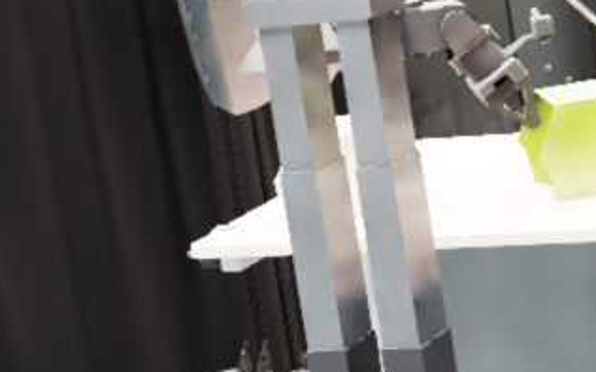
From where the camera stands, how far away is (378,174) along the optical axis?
309.5cm

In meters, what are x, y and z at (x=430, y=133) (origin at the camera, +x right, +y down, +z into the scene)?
(0.254, -0.101, 5.421)

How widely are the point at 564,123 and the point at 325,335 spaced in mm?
613

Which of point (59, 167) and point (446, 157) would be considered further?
point (59, 167)

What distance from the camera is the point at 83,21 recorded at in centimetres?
538.9

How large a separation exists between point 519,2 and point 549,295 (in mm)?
1433

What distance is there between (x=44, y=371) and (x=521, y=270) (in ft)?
4.450

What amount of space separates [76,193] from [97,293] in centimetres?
19.5

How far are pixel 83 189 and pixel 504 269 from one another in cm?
144.7

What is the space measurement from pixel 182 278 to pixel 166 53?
434 millimetres

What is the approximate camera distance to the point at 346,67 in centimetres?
308.3

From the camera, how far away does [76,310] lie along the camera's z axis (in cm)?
516.2

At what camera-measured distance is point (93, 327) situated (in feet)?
17.541

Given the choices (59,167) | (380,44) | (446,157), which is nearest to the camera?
(380,44)

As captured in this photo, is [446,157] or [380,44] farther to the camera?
[446,157]

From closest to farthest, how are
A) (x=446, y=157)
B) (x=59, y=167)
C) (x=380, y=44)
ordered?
(x=380, y=44), (x=446, y=157), (x=59, y=167)

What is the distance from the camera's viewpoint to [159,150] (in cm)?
542.8

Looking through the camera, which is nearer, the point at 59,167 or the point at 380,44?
the point at 380,44

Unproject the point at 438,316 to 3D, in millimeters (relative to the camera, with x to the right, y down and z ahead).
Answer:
(157, 145, 3170)

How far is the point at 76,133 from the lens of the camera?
530.8cm

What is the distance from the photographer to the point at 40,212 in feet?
16.765

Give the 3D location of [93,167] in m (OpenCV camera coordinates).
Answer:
(-0.384, -0.036, 5.342)

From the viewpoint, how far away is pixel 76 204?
5.319 m
